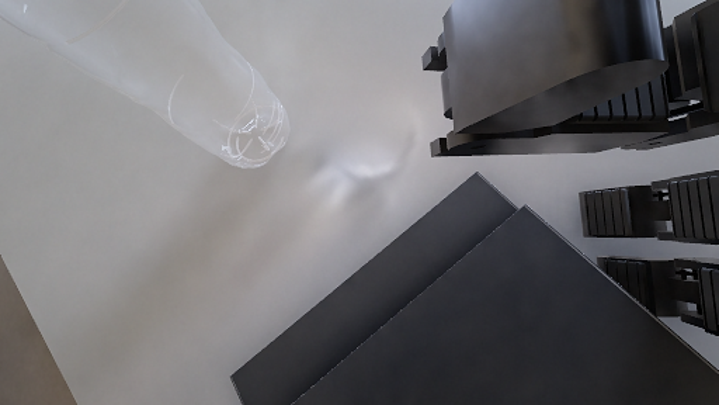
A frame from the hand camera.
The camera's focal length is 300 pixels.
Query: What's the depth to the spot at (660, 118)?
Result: Approximately 61 mm.
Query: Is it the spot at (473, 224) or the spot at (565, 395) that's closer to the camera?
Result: The nearer one is the spot at (565, 395).
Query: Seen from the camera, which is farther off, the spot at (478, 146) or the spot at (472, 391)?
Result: Farther: the spot at (472, 391)
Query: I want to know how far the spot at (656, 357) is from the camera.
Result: Close to 101 mm.
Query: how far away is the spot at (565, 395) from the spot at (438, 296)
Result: ~52 mm
